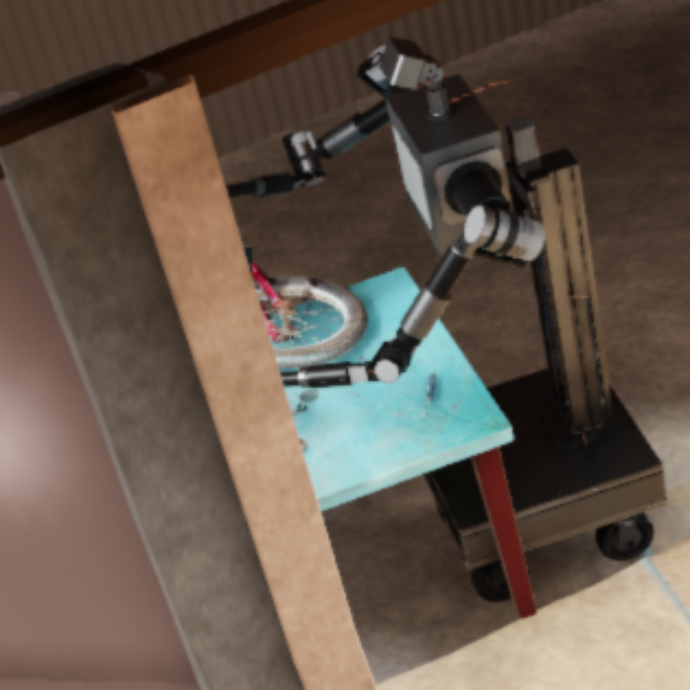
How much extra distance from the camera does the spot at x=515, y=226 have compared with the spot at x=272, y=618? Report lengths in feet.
2.3 ft

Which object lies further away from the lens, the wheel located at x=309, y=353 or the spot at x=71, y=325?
The wheel located at x=309, y=353

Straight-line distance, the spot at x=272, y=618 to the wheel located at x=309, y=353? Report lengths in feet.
4.5 ft

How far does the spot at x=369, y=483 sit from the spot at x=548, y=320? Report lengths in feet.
2.3 ft

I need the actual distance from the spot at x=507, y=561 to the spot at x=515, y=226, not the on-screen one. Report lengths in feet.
3.3 ft

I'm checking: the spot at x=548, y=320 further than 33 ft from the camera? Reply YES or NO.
NO

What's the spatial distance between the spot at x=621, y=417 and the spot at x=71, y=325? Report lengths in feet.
7.5 ft

